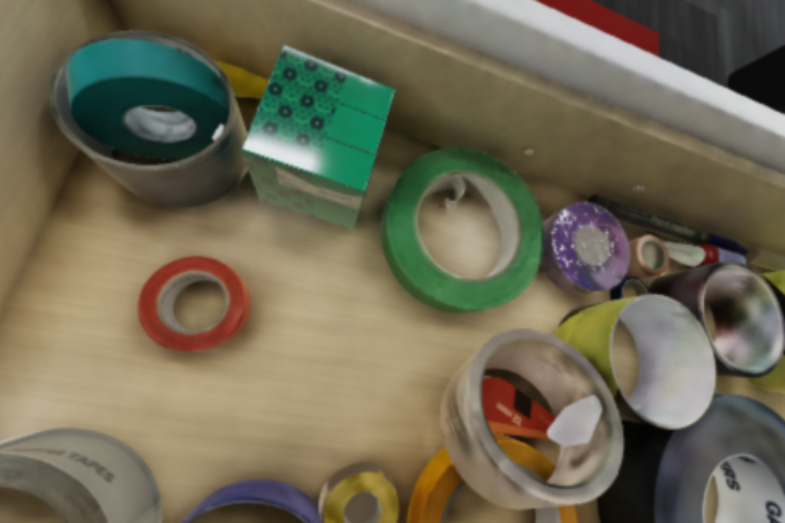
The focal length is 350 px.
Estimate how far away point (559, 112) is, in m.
0.225
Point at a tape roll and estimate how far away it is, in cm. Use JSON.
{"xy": [682, 382], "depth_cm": 25.1}
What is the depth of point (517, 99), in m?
0.221
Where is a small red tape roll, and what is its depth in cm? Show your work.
Location: (162, 297)
Opposite edges: (194, 256), (194, 350)
Apparent size = 350 - 256 = 94 px
True size ≈ 5.3 cm
Depth = focal length * true size / apparent size = 350 * 5.3 / 94 = 19.7 cm
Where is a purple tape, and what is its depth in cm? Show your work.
Location: (594, 243)
Opposite edges: (585, 202), (585, 294)
Apparent size = 294 - 202 = 92 px
True size ≈ 7.4 cm
Depth = focal length * true size / apparent size = 350 * 7.4 / 92 = 28.2 cm
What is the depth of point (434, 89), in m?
0.225
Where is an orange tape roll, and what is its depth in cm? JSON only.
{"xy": [441, 480], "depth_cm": 20.7}
